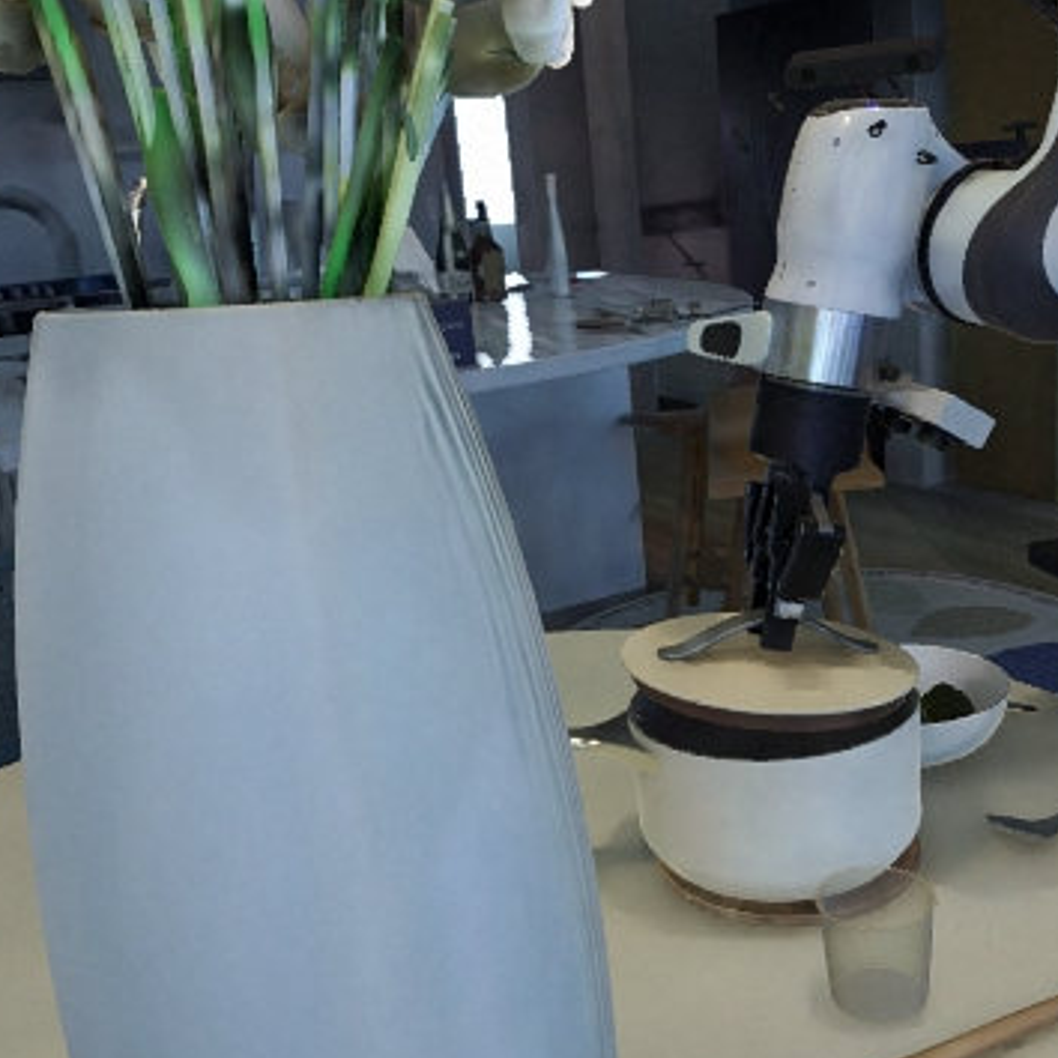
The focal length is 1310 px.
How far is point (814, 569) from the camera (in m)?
0.828
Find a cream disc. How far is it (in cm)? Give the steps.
Position in the image: (715, 659)
Endpoints: (622, 654), (917, 684)
Size in the image = sqrt((917 - 622)^2 + (684 - 654)^2) = 297 px
Real size: about 19.6 cm
Distance from the camera = focal length * real size / size in the image = 1310 * 19.6 / 297 = 86.5 cm
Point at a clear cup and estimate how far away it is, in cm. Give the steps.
Position in the image: (886, 957)
Endpoints: (877, 867), (877, 1022)
Size in the image = 1022 - 867 = 155 px
Real size: about 8.8 cm
Distance from the camera = focal length * real size / size in the image = 1310 * 8.8 / 155 = 74.4 cm
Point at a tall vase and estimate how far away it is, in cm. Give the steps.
Position in the image: (201, 760)
Endpoints: (27, 802), (573, 752)
Size in the image = sqrt((573 - 27)^2 + (802 - 752)^2) = 548 px
Real size: about 16.9 cm
Distance from the camera = focal length * real size / size in the image = 1310 * 16.9 / 548 = 40.4 cm
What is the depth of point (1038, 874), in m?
0.886
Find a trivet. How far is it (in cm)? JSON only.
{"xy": [796, 913], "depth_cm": 84.5}
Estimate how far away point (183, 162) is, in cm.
37.2
